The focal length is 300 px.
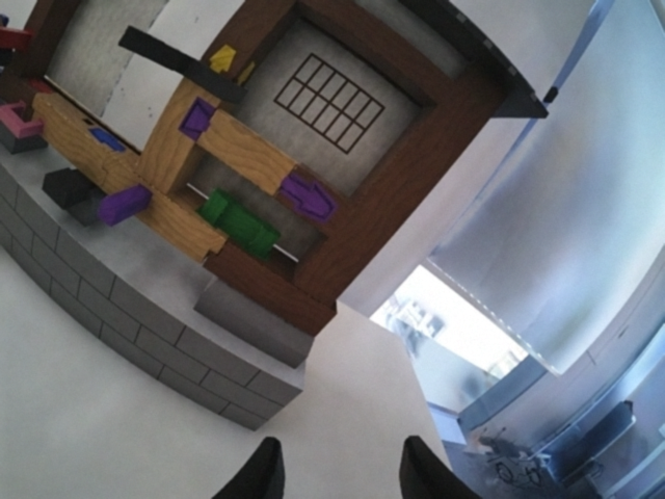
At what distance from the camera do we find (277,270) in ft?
0.624

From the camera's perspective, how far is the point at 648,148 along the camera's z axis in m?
0.809

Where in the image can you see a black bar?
(167, 58)

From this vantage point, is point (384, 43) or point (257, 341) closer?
point (384, 43)

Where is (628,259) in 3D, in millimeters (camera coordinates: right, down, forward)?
(1624, 54, 1072)

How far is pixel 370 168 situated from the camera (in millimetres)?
197

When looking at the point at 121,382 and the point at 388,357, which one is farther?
the point at 388,357

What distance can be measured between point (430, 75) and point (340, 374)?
0.346 meters

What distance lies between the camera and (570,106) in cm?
73.8

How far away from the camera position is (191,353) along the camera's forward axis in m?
0.182

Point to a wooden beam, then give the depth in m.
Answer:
(176,229), 0.172 m

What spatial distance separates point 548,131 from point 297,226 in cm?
101.9

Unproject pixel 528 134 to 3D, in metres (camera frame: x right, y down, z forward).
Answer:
(0.637, -0.373, 0.780)

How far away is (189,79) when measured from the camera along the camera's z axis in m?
0.137

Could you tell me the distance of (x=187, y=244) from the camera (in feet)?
0.578

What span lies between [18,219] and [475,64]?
0.339m

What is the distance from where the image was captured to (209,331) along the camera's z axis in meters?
0.182

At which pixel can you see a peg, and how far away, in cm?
[135, 203], 14.6 cm

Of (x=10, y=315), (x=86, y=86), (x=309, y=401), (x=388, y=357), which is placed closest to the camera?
(x=10, y=315)

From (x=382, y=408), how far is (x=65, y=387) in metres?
0.358
